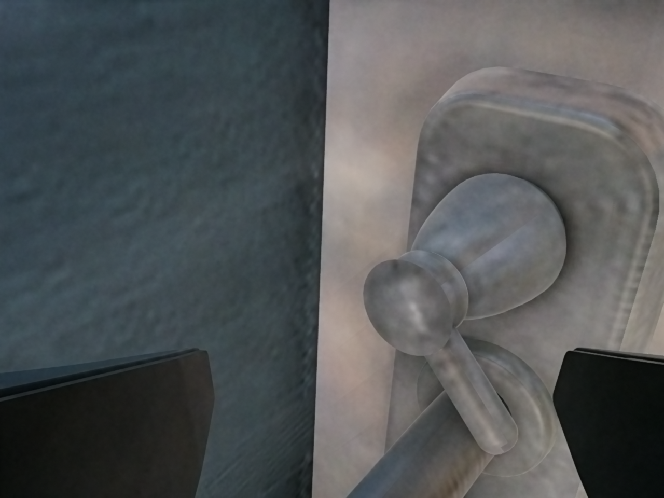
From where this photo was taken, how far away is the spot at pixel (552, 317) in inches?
5.7 inches
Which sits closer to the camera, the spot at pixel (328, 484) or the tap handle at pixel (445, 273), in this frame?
The tap handle at pixel (445, 273)
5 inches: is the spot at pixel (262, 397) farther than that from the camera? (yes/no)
Yes
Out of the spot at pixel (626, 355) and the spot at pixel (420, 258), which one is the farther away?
The spot at pixel (420, 258)
